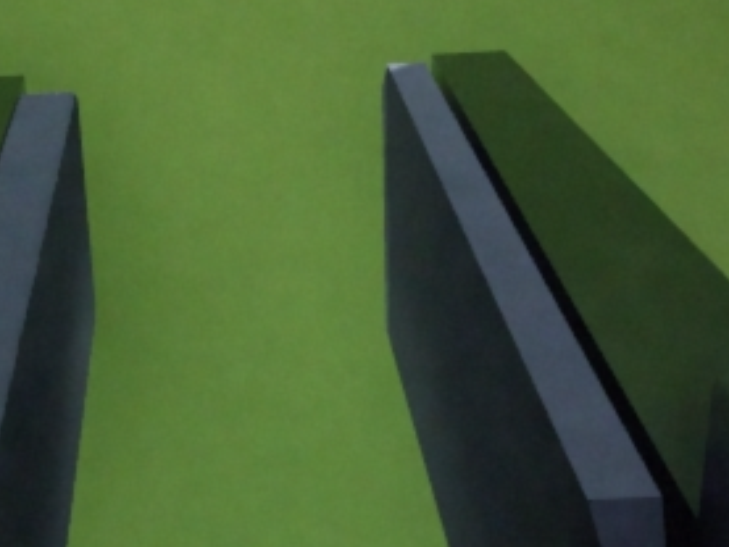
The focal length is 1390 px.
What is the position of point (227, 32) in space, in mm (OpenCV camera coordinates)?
(-12, -21, 118)

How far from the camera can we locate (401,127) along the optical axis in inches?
2.79

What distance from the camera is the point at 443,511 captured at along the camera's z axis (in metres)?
0.064

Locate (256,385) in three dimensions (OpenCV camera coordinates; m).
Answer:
(-0.009, 0.009, 0.116)

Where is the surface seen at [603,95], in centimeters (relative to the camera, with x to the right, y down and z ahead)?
(2.1, -1.5, 12.4)

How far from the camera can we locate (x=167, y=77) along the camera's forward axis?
11.7 cm

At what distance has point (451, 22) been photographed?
0.400 feet

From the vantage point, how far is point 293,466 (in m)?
0.116

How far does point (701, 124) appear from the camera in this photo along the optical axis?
125 millimetres

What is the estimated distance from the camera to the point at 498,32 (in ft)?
0.402

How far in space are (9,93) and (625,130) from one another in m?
0.066

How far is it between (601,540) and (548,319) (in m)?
0.011

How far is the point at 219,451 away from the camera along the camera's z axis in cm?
11.5

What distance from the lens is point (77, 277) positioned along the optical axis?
7.0 cm
